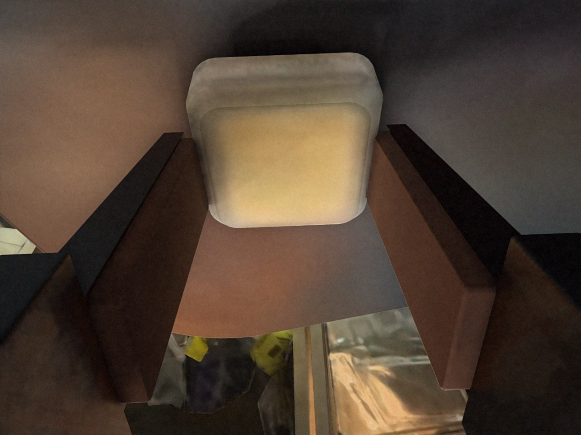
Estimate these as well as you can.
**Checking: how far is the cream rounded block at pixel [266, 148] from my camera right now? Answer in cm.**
7.4

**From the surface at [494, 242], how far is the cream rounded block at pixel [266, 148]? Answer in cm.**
4.2

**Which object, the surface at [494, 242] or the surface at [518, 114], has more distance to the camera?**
surface at [518, 114]

